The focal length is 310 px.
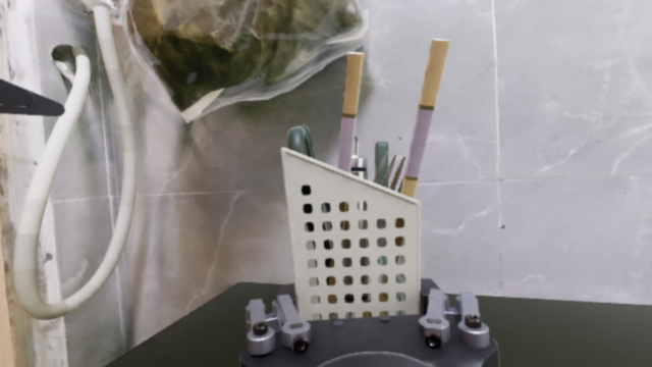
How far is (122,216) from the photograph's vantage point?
405 mm

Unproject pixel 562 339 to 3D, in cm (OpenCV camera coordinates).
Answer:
(21.0, 13.9, 27.3)

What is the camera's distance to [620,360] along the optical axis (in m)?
0.241

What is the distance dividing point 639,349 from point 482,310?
12.0cm

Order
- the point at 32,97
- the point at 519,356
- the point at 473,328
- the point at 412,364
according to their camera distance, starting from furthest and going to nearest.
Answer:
1. the point at 519,356
2. the point at 32,97
3. the point at 473,328
4. the point at 412,364

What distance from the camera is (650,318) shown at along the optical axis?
0.986 feet

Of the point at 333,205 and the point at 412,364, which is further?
the point at 333,205

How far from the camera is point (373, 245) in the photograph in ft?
0.556

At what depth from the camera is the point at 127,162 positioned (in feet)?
1.345

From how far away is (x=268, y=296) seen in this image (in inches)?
16.08

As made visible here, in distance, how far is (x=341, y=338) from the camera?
11.9cm

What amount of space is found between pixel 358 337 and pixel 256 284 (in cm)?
36.5

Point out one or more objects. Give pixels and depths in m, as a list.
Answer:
- white hose (32, 210): 0.325 m
- wooden chopstick (351, 57): 0.142 m
- green handled kitchen scissors (301, 143): 0.173 m
- perforated utensil holder (300, 167): 0.169 m

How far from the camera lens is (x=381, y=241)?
211 mm

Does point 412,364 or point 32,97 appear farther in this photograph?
point 32,97

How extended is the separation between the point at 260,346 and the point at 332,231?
0.074 metres

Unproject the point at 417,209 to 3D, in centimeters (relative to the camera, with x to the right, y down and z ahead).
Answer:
(4.9, 1.4, 16.7)

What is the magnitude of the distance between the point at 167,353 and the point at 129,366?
0.030 metres
